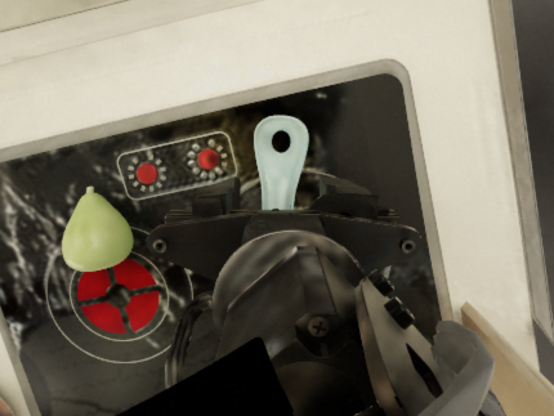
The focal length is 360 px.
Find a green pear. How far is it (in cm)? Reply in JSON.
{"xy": [90, 250], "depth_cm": 18.1}
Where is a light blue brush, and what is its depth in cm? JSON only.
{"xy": [284, 175], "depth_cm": 20.6}
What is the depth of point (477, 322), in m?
0.209
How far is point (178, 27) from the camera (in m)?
0.203
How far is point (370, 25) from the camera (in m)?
0.202
